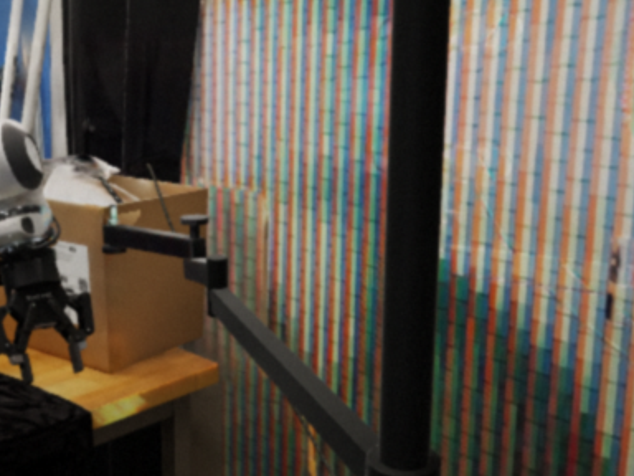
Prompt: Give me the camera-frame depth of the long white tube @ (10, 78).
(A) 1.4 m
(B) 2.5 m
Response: B

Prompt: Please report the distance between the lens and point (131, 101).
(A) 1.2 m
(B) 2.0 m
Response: B

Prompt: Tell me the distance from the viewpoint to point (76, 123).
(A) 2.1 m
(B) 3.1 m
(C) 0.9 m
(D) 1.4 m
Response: A

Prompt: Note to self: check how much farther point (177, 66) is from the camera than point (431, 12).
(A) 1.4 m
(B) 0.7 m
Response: A

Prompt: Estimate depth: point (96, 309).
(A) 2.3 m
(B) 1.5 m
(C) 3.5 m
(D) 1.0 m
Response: B

